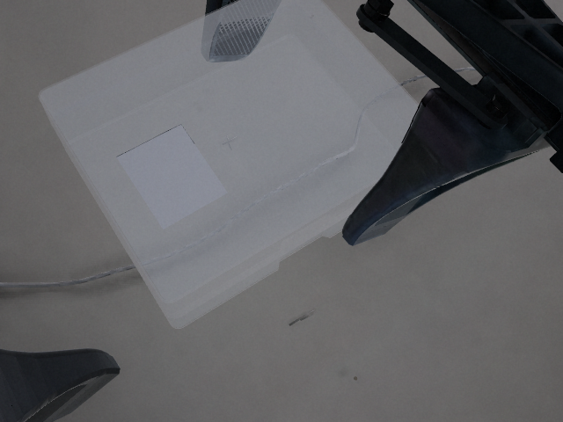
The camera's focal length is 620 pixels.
The camera's distance to the cable seen at [106, 272] comes out to eleven inches.
Seen from the camera, the surface at [236, 328] lies at a depth of eleven inches.
Of the clear case seen at [201, 112] and the surface at [416, 355], the one in front from the camera's view is the clear case seen at [201, 112].
From the viewpoint of this photo, the surface at [188, 392] is eleven inches away.
The range from the camera to the surface at [205, 403] is eleven inches.
The surface at [544, 255] lies at roughly thirteen inches from the camera.
